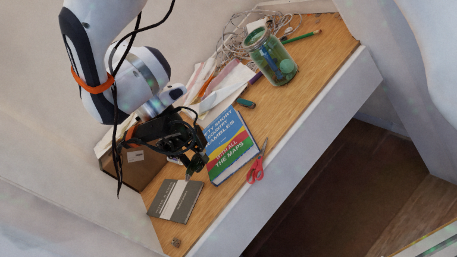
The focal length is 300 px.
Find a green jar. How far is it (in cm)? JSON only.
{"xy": [270, 55], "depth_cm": 84.1}
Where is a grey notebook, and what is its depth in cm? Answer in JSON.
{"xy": [175, 196], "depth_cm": 92.5}
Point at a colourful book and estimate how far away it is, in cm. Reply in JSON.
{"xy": [228, 142], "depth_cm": 86.6}
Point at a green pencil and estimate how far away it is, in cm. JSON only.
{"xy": [291, 41], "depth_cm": 103.5}
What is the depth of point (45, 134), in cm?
104.8
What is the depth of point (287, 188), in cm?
83.2
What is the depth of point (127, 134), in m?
0.68
